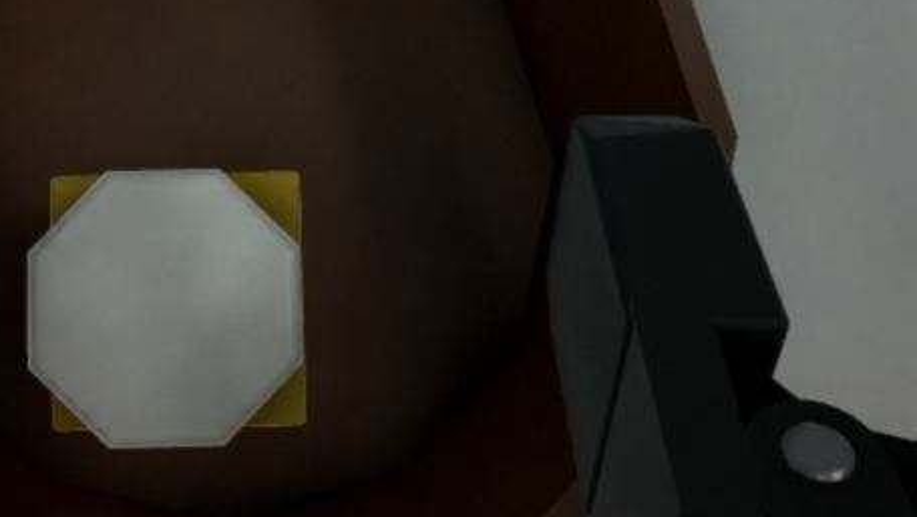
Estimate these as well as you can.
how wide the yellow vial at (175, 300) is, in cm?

about 1.9 cm

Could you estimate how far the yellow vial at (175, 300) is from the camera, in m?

about 0.103 m

